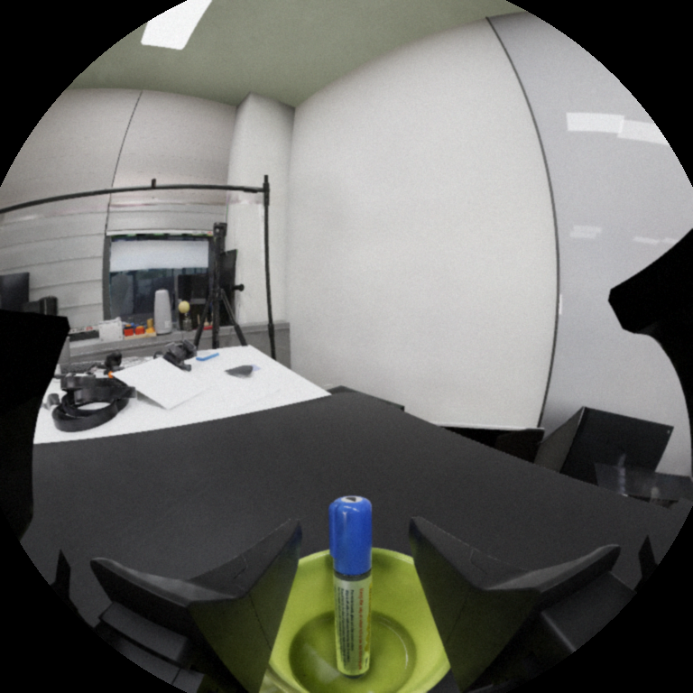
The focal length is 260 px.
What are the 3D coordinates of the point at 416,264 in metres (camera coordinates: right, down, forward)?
(0.333, -0.389, 1.182)

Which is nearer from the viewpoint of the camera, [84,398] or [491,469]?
[491,469]

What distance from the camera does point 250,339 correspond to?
173.9cm

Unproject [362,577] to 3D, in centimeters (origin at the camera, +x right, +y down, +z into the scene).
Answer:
(0.7, 10.0, 8.3)

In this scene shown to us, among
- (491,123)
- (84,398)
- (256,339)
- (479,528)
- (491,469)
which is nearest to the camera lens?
(479,528)

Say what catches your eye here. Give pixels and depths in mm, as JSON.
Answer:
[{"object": "black strap roll", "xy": [108, 387], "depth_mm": 407}, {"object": "white paper sheet", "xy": [144, 378], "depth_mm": 573}, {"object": "marker", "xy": [352, 636], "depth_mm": 70}]

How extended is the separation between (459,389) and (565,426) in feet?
1.78

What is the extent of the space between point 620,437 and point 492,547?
97.5 cm

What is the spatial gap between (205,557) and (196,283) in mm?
1657

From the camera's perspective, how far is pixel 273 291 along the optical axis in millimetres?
1874

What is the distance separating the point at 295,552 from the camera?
74mm

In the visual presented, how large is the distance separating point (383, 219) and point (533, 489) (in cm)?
133.3

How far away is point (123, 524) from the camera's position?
155 mm

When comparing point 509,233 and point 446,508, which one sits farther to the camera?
point 509,233

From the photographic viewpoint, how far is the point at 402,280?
124.7 centimetres

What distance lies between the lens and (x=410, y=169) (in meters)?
1.10

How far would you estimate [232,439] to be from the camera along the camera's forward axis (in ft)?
1.20

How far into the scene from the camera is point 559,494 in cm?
20.6
